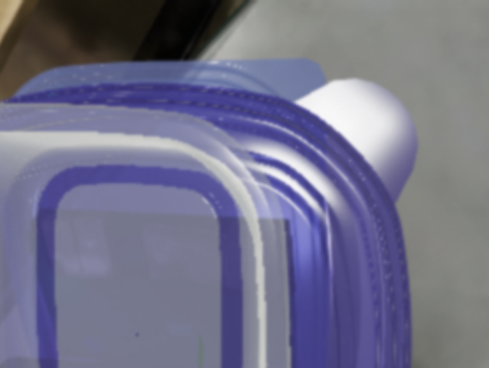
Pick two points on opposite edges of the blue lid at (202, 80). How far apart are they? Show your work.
True size ~ 9.9 cm
Edges: (28, 80), (326, 80)
Size in the image = 326 - 28 = 298 px
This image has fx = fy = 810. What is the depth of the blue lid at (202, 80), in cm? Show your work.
Distance from the camera = focal length * true size / size in the image = 810 * 9.9 / 298 = 26.9 cm
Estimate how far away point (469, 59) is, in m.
0.304
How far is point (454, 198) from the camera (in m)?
0.311
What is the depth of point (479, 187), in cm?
30.9
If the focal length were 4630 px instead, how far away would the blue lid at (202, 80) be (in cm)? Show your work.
Distance from the camera = focal length * true size / size in the image = 4630 * 9.9 / 298 = 153.8 cm
